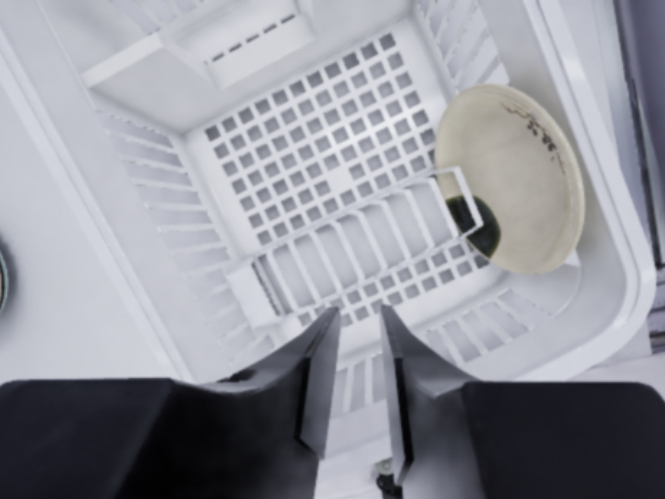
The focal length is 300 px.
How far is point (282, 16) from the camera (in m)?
0.302
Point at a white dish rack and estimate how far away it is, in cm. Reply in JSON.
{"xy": [72, 61], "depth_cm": 22.6}
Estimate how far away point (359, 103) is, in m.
0.308
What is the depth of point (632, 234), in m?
0.182
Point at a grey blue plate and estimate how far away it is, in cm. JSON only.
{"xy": [5, 290], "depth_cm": 34.5}
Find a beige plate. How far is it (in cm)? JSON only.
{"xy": [511, 196], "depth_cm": 24.5}
